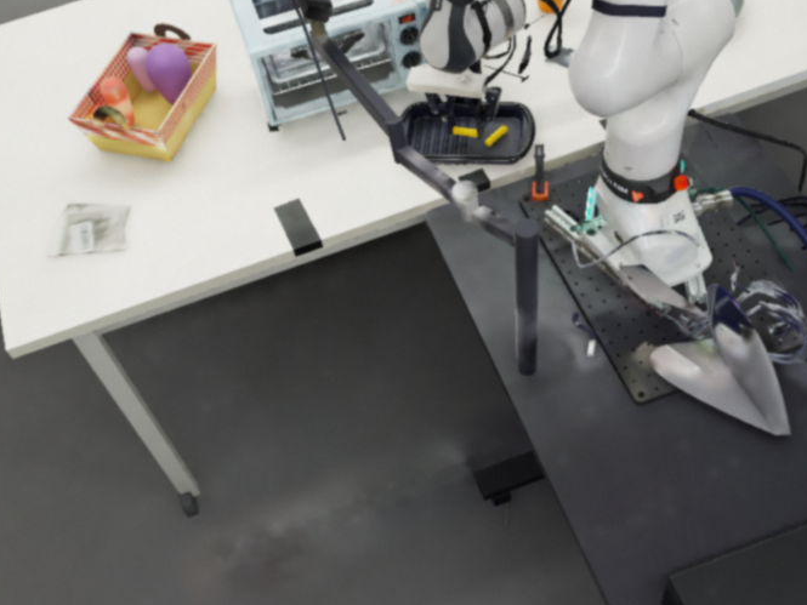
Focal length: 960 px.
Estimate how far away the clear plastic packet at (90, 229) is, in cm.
183.9
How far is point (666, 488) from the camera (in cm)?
134.8
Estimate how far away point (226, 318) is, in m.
2.551
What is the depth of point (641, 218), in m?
1.449
